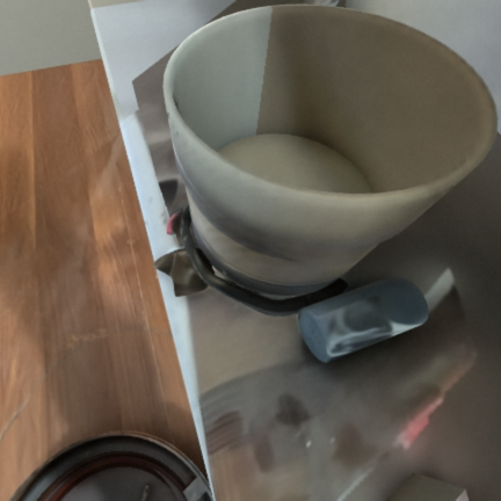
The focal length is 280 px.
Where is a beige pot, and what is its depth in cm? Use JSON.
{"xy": [256, 158], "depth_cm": 23.9}
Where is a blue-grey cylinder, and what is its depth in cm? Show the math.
Position in the image: (371, 324)
Opposite edges: (304, 339), (422, 292)
Size in the image = sqrt((422 - 304)^2 + (339 - 292)^2) = 127 px
Real size: about 7.7 cm
Distance from the camera = focal length * real size / size in the image = 280 * 7.7 / 127 = 17.0 cm
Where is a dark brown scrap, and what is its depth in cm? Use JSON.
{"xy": [180, 270], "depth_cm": 21.1}
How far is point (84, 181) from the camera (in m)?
0.571
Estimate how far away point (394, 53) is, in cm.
17.4
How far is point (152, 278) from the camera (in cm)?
46.9
